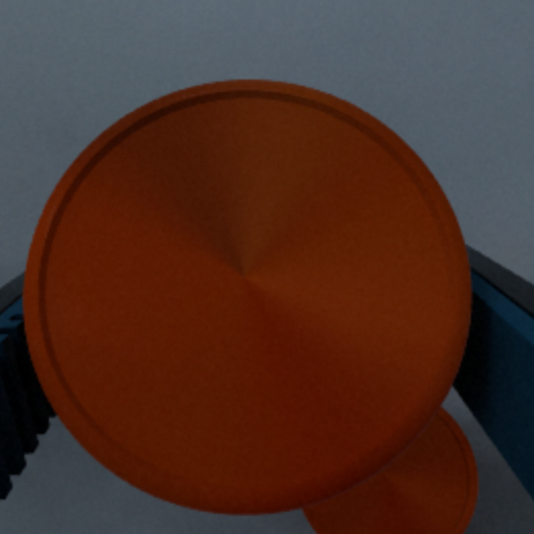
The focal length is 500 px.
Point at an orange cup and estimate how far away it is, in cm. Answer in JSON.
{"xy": [272, 239], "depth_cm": 6.0}
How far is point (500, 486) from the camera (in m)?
0.210
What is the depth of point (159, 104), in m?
0.063
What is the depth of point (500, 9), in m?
0.266
